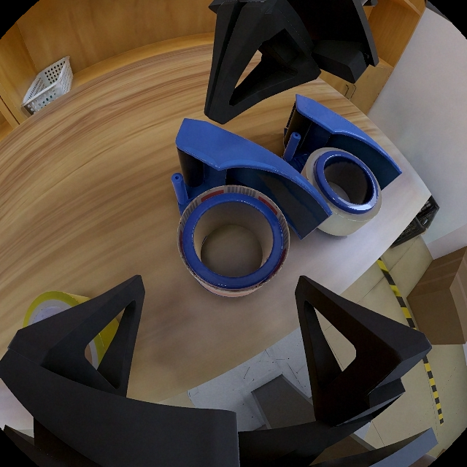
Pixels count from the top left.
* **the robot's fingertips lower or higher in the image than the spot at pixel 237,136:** Lower.
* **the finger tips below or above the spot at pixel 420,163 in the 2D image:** Below.
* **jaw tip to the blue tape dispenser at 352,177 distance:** 191 millimeters.
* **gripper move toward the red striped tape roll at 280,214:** 44 millimeters to the right / 20 millimeters up / 50 millimeters forward.
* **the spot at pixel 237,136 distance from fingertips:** 121 millimeters.
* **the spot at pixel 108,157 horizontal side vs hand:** Left.
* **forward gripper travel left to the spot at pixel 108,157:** 165 millimeters.
